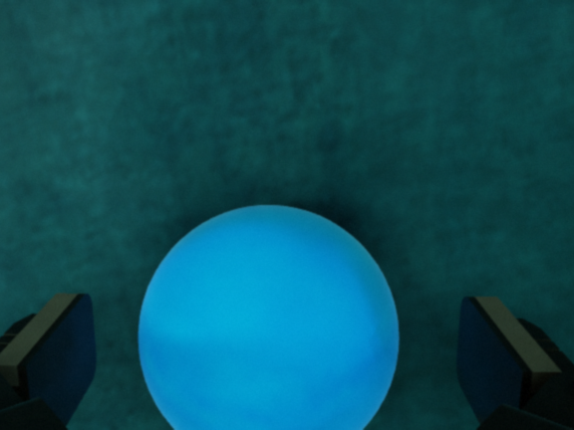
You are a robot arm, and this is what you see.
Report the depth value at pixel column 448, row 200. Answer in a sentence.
Its depth is about 0.175 meters.

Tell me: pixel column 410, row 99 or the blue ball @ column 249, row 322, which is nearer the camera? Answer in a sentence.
The nearer one is the blue ball @ column 249, row 322.

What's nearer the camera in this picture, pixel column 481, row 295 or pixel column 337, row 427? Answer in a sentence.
Pixel column 337, row 427 is closer.

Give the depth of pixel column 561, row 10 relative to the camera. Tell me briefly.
Somewhere near 0.163 meters.

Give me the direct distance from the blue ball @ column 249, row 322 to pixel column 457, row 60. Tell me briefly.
Looks like 0.092 meters.

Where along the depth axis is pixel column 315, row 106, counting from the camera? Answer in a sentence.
Its depth is about 0.168 meters.

